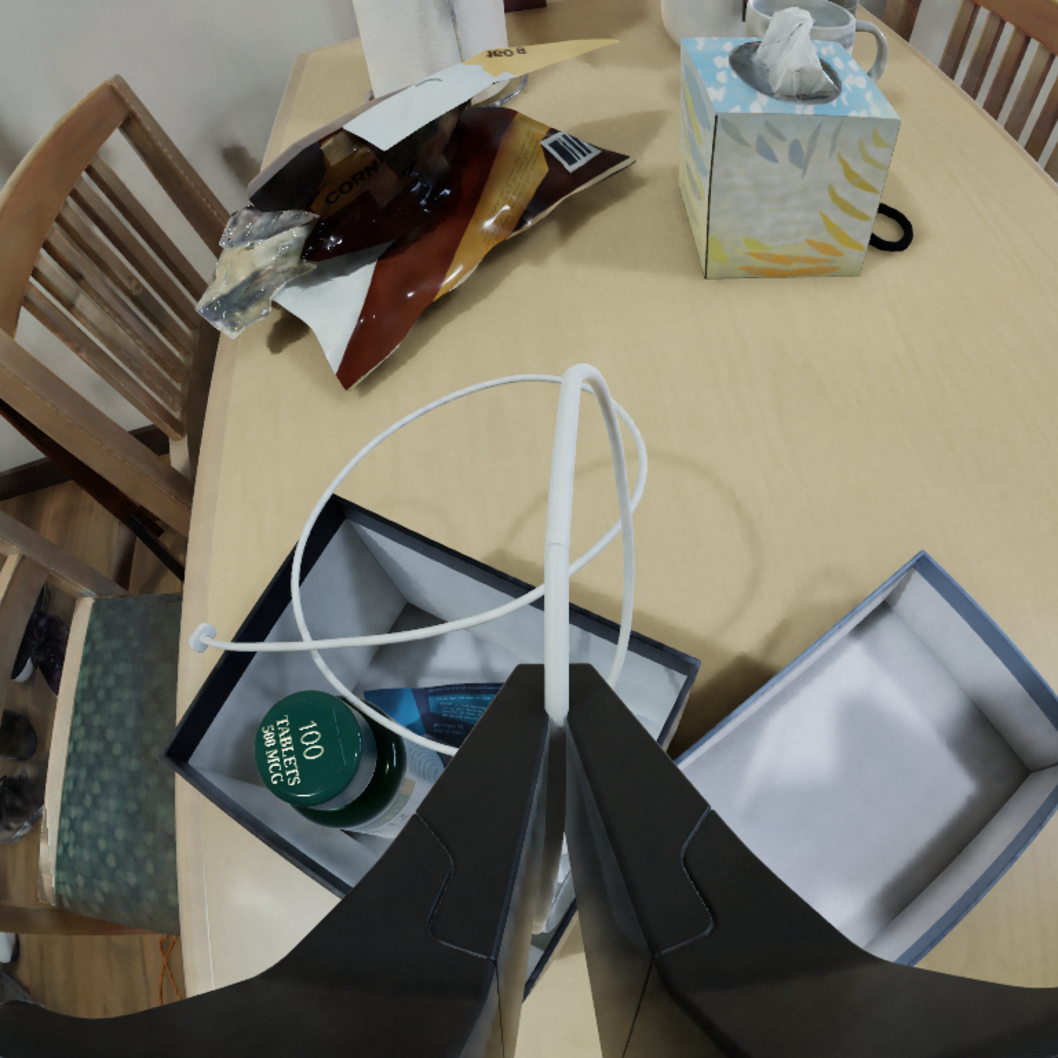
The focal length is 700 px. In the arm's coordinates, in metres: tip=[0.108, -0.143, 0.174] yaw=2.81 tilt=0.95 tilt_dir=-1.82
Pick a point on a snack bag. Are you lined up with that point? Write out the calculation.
Snack bag: pixel (402, 142)
Going straight down, the gripper lands at: (596, 810)
Offset right in the picture ≈ -0.095 m
Offset up in the picture ≈ 0.368 m
Picture right, in the arm's axes = (cos(yaw), sin(yaw)) = (cos(2.81), sin(2.81)) = (-0.946, 0.326)
Picture up, in the arm's axes = (-sin(yaw), cos(yaw)) = (-0.326, -0.946)
Move = offset right × picture right + offset up × picture up = -0.095 × (-0.946, 0.326) + 0.368 × (-0.326, -0.946) = (-0.030, -0.379) m
Target = tip + move = (0.108, -0.143) + (-0.030, -0.379) = (0.078, -0.522) m
Length of the move = √((-0.030)² + (-0.379)²) = 0.380 m
Lined up (within 0.02 m)? 0.380 ≥ 0.02, so no
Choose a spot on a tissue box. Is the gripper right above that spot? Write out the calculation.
Tissue box: pixel (807, 197)
Going straight down, the gripper lands at: (596, 810)
Offset right in the picture ≈ 0.152 m
Offset up in the picture ≈ 0.327 m
Picture right, in the arm's axes = (cos(yaw), sin(yaw)) = (cos(2.81), sin(2.81)) = (-0.946, 0.326)
Picture up, in the arm's axes = (-sin(yaw), cos(yaw)) = (-0.326, -0.946)
Move = offset right × picture right + offset up × picture up = 0.152 × (-0.946, 0.326) + 0.327 × (-0.326, -0.946) = (-0.250, -0.260) m
Target = tip + move = (0.108, -0.143) + (-0.250, -0.260) = (-0.142, -0.403) m
Length of the move = √((-0.250)² + (-0.260)²) = 0.361 m
Lined up (within 0.02 m)? 0.361 ≥ 0.02, so no
